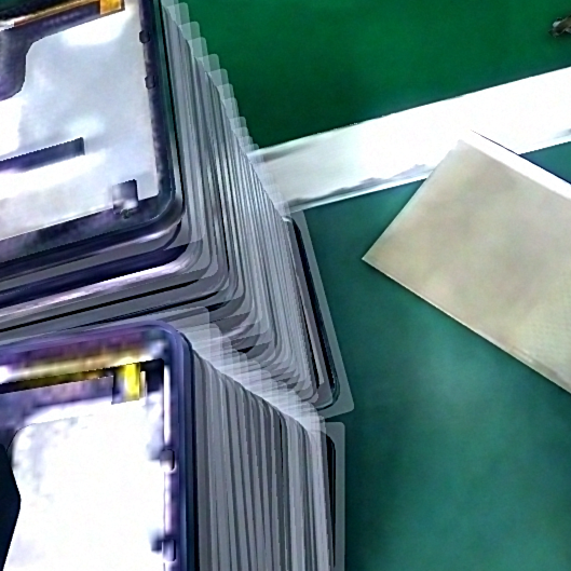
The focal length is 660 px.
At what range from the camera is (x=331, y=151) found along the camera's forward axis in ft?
1.374

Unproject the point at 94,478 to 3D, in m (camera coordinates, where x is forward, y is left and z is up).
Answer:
(0.178, 0.050, -0.051)

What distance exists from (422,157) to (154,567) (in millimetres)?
302

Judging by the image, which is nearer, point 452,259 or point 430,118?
point 452,259

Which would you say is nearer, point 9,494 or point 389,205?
point 9,494

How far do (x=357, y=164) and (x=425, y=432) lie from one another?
171 millimetres

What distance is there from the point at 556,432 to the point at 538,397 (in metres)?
0.019

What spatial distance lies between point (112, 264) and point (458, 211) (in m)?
0.230

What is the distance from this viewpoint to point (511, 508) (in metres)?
0.309

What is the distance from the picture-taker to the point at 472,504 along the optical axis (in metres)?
0.314

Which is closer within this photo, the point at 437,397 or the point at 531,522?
the point at 531,522

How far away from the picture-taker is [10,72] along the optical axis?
0.251m

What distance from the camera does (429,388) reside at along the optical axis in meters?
0.342

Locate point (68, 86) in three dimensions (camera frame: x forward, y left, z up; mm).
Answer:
(241, 77, 71)

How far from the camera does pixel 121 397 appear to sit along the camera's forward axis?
18.4cm

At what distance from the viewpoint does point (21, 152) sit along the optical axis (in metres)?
0.234

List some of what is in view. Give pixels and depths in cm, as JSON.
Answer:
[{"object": "beige sheet", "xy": [544, 288], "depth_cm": 34.7}]

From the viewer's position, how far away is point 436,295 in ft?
1.182
